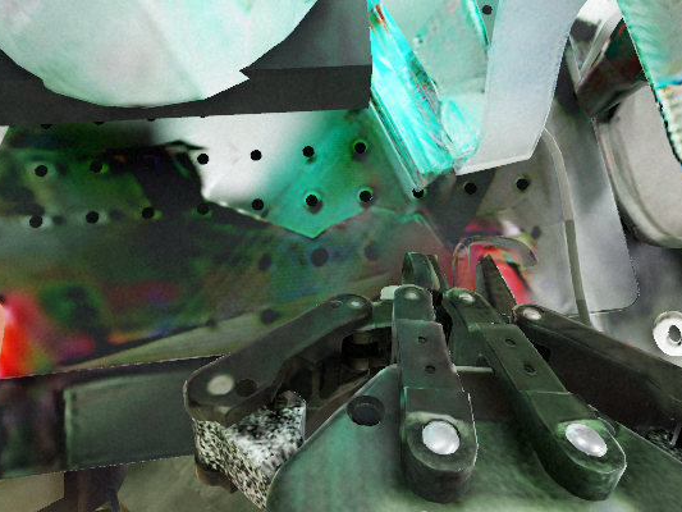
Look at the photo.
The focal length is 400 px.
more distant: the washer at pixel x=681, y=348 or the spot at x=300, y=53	The washer at pixel x=681, y=348
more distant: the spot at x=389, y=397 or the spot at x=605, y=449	The spot at x=389, y=397
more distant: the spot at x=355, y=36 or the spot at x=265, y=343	The spot at x=355, y=36
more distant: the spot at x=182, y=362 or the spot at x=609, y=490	The spot at x=182, y=362
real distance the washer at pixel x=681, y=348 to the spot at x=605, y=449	16.2 cm
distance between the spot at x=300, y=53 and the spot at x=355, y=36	2.2 cm
